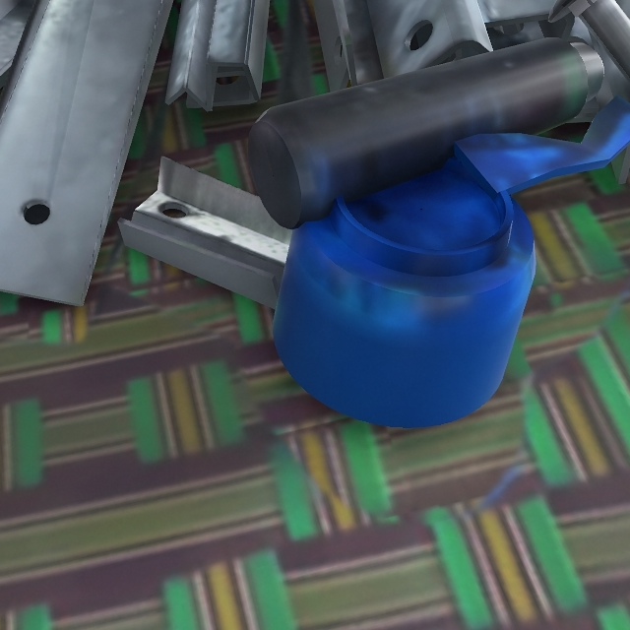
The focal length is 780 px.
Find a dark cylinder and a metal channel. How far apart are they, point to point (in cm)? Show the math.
Dark cylinder: at (521, 83), depth ~ 21.9 cm
Metal channel: at (237, 28), depth ~ 27.0 cm
Gap in the image plane ~ 8.5 cm
Depth gap = 27.0 - 21.9 = 5.1 cm
Straight-line distance = sqrt(gap in the image plane**2 + depth gap**2) = sqrt(8.5**2 + 5.1**2) = 9.9 cm
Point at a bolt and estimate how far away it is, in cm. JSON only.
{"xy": [622, 31], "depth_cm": 23.7}
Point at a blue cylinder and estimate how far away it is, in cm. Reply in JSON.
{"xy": [420, 293], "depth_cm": 19.0}
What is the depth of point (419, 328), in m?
0.193
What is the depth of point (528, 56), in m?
0.223
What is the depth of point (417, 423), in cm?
21.6
